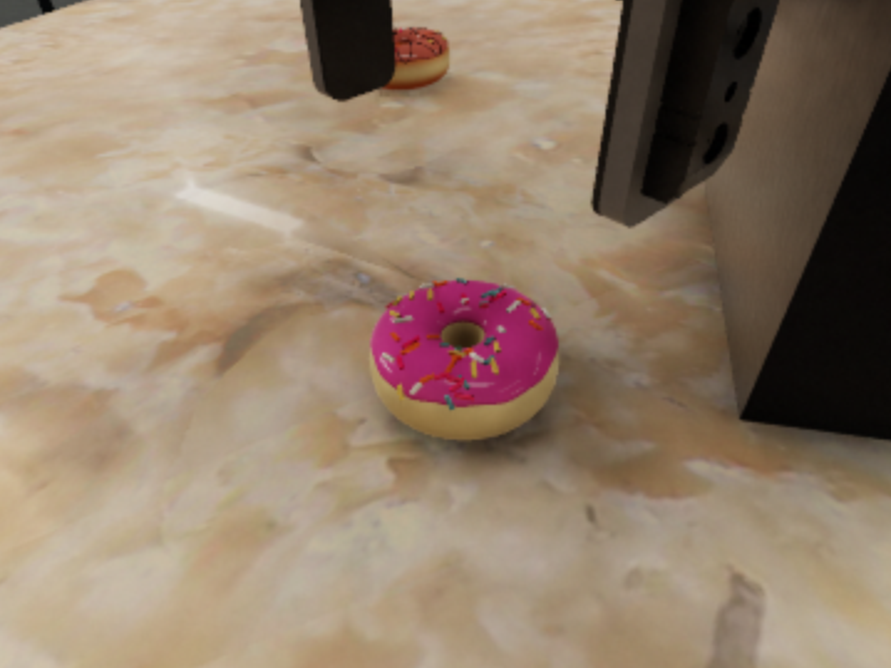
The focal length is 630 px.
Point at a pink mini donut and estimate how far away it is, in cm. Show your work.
Location: (497, 376)
Edges: (370, 358), (558, 358)
Apparent span = 558 − 370 = 188 px
Real span ≈ 5.2 cm
Depth = focal length × real span / apparent span = 630 × 5.2 / 188 = 17.4 cm
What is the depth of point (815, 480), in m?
0.160
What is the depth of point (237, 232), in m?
0.271
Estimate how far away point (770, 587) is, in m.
0.140
